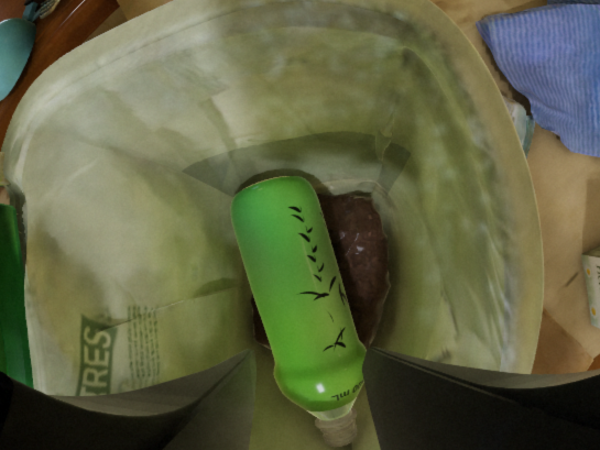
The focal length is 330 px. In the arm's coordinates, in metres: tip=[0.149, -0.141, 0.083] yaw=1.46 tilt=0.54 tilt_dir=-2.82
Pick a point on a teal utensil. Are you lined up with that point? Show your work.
Teal utensil: pixel (13, 46)
Where the gripper would land: (338, 292)
Gap right in the image ≈ -0.246 m
Gap up in the image ≈ 0.199 m
Image right, in the arm's axes = (cos(yaw), sin(yaw)) = (cos(1.46), sin(1.46)) = (0.111, 0.994)
Image up, in the arm's axes = (-sin(yaw), cos(yaw)) = (-0.994, 0.111)
Move = gap right · image right + gap up · image up = -0.246 · (0.111, 0.994) + 0.199 · (-0.994, 0.111) = (-0.225, -0.222) m
Target = tip + move = (0.149, -0.141) + (-0.225, -0.222) = (-0.076, -0.363) m
Length of the move = √((-0.225)² + (-0.222)²) = 0.316 m
Lined up (within 0.02 m)? 0.316 ≥ 0.02, so no
